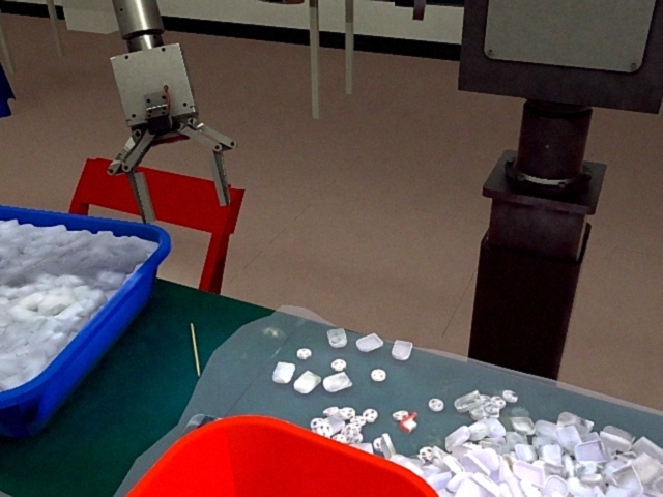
does the blue tray seen at x=98, y=337 sit further than 50 inches away from the lens no
How far back from the lens is the point at x=44, y=464 in inches? Just the number. 28.9
Is the translucent plastic cover seen at x=472, y=400 at a shallower depth than the point at x=526, y=257? yes
i need the depth for the point at x=110, y=206
Answer in inches. Just the number. 56.7
Measure how far the translucent plastic cover seen at x=472, y=400 and the blue tray seen at x=98, y=337 are from each other. Answer in inches. Just the number. 18.2
From the camera, how far is the point at x=526, y=124 in inches? Just the number. 40.0
which one closer to camera, the point at x=624, y=13 or the point at x=314, y=457? point at x=314, y=457
Tell me the distance between the camera and the point at x=171, y=65. Answer in inches. Just the number. 30.7
